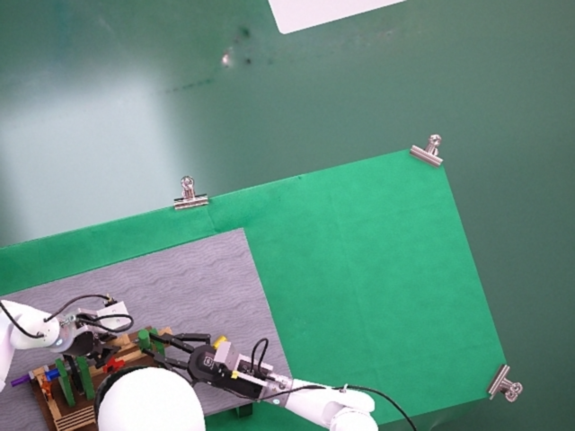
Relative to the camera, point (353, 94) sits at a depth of 5.8 m.
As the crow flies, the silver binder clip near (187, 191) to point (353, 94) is 1.0 m.
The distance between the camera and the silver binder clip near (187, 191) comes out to 4.9 m.
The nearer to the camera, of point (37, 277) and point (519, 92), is point (37, 277).
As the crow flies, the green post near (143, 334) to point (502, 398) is 1.3 m.
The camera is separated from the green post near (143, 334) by 4.4 m.
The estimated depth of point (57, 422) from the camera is 4.5 m.
